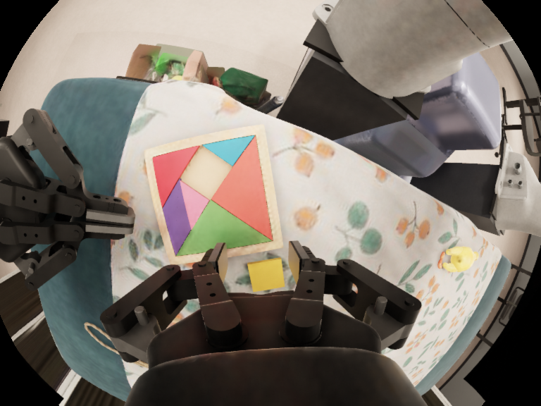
Where along the depth axis is pixel [315, 119], counting from the camera (inches)? Return JSON.
=> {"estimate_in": 14.3}
What depth does the camera see the colorful tangram puzzle board at [202, 168] at (inches)? Return JSON.
=> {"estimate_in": 7.1}
How far does the camera sit from the yellow rubber chicken toy at [463, 263] (inches)? Return JSON.
=> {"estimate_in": 8.5}
Pixel [356, 53] closer than pixel [442, 213]? Return JSON.
=> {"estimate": true}
